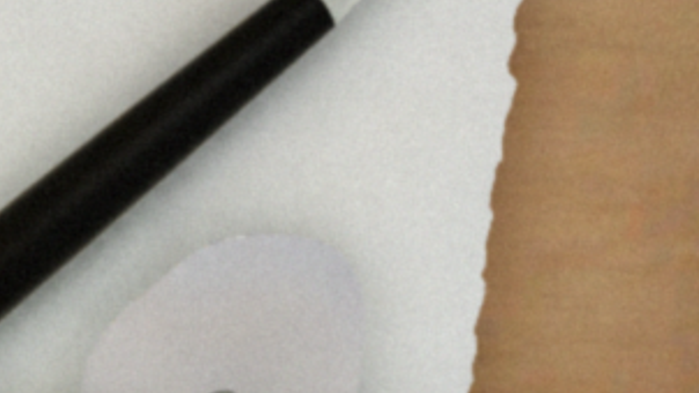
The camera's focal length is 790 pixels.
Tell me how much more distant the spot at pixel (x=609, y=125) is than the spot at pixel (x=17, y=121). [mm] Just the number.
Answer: 40
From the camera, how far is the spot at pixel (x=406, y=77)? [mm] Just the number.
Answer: 116
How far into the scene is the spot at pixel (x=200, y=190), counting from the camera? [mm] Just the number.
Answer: 113
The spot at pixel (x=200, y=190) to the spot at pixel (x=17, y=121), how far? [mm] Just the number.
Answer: 28
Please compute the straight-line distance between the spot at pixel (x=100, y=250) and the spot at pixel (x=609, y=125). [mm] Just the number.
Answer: 92
